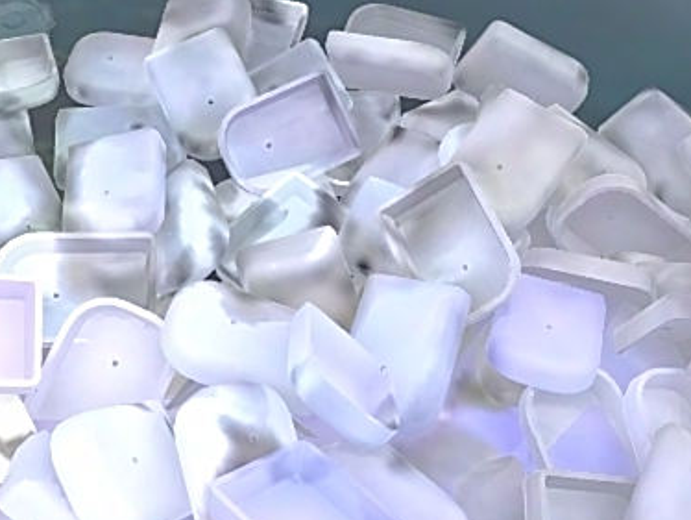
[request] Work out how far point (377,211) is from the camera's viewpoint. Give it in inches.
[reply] 8.7 inches
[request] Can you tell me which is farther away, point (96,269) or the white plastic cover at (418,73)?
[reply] The white plastic cover at (418,73)
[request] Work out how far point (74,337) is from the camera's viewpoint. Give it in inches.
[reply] 8.0 inches
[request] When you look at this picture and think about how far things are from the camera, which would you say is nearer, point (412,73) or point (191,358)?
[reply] Point (191,358)
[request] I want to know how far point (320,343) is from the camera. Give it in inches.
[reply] 8.0 inches
